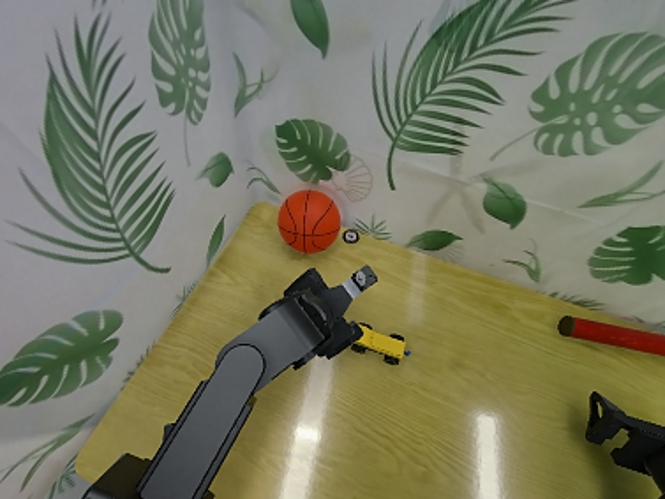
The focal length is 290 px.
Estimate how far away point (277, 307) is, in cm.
31.6
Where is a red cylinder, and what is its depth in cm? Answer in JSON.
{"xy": [614, 335], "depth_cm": 52.9}
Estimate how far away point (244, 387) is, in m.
0.27
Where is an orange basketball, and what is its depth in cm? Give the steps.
Position in the image: (297, 226)
Edges: (308, 189), (308, 253)
Size in the image = 253 - 189 = 64 px
Actual size ≈ 12.3 cm
Distance = focal length × actual size / size in the image = 290 × 12.3 / 64 = 55.7 cm
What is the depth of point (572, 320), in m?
0.54
